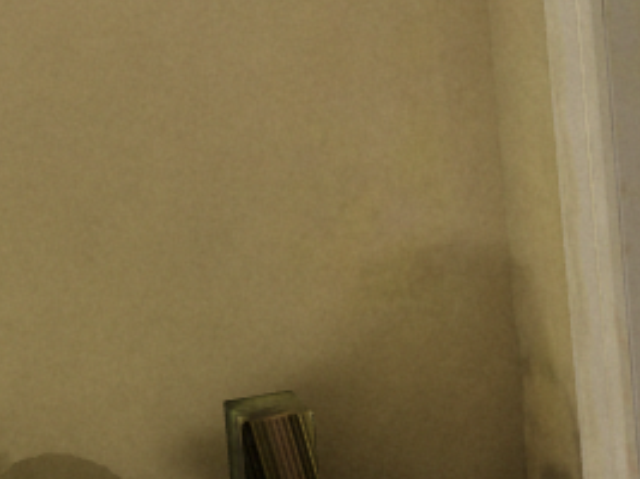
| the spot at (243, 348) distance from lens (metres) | 1.76 |
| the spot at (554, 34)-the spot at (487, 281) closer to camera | spot at (554, 34) |
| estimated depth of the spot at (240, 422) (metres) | 1.70 |
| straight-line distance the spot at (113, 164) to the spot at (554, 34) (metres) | 0.34 |
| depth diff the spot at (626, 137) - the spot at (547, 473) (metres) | -0.25 |
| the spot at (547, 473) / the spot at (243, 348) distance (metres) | 0.23 |
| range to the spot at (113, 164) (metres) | 1.72 |
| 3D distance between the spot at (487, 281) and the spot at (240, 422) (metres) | 0.22 |
